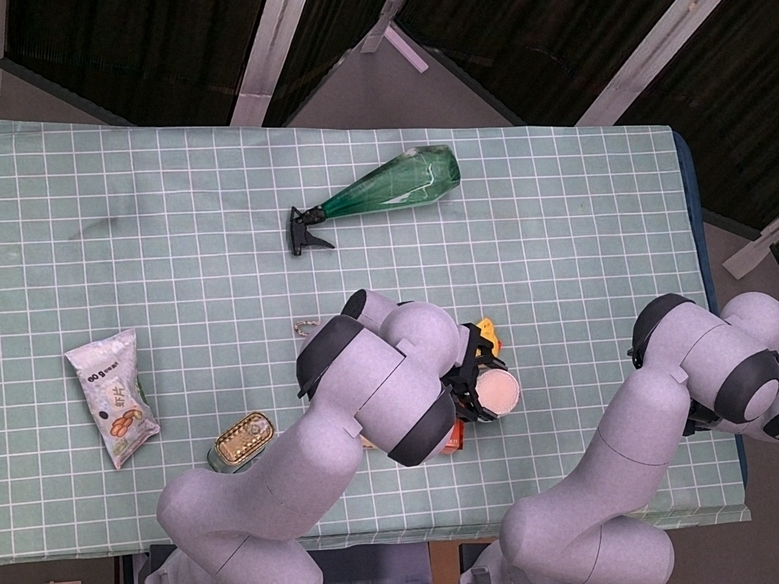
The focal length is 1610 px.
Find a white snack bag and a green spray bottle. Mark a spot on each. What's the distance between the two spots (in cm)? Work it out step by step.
White snack bag: at (130, 417), depth ≈ 250.6 cm
Green spray bottle: at (402, 182), depth ≈ 270.2 cm
Offset in the image plane ≈ 57.0 cm
Depth offset = 270.2 - 250.6 = 19.6 cm
Straight-line distance = sqrt(offset in the image plane^2 + depth offset^2) = sqrt(57.0^2 + 19.6^2) = 60.3 cm
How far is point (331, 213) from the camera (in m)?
2.706
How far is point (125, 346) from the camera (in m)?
2.535
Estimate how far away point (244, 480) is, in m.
2.061
